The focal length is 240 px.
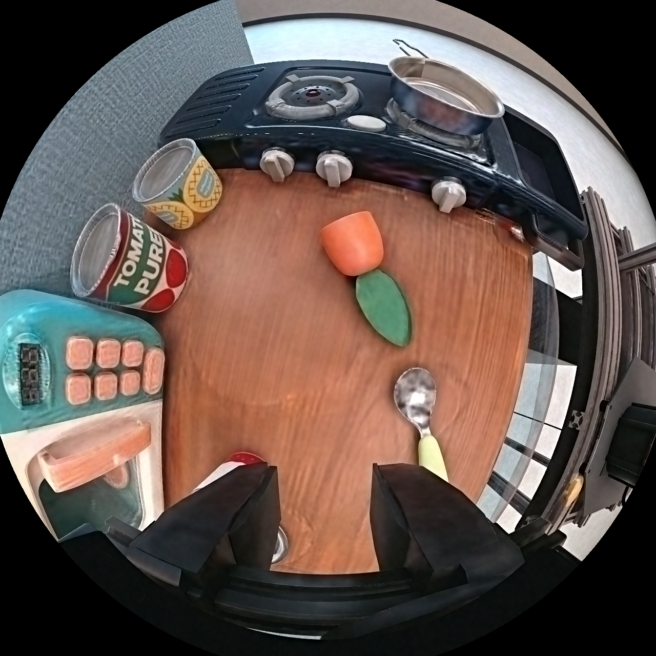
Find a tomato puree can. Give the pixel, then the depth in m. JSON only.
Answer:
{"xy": [121, 276], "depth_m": 0.106}

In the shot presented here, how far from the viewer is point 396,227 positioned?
0.168 metres

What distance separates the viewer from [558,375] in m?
0.781

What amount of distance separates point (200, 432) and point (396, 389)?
158 millimetres

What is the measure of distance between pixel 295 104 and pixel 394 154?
0.102m

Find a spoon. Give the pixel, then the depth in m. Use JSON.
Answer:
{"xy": [412, 387], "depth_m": 0.155}

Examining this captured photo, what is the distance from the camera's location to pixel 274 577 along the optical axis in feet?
0.080

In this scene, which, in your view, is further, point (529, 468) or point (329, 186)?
point (529, 468)

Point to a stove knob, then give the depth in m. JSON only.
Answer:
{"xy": [336, 170], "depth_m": 0.149}

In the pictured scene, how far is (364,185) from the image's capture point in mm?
173

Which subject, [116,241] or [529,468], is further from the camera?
[529,468]

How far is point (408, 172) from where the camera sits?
150mm

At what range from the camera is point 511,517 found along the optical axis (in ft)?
2.375

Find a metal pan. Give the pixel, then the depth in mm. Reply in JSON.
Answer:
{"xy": [445, 105], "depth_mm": 94}

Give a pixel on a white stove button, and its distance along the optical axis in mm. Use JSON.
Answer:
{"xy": [357, 124], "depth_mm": 131}

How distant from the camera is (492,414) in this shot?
153 mm

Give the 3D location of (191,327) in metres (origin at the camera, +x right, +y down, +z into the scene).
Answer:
(-0.110, 0.000, 0.170)

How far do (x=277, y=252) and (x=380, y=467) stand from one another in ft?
0.517

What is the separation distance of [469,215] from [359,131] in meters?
0.117

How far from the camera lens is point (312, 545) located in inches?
5.91

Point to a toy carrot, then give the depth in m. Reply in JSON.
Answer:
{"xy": [356, 247], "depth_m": 0.133}

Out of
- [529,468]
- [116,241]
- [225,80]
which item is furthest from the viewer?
[529,468]

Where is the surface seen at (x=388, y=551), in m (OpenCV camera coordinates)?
(0.013, 0.047, 0.033)
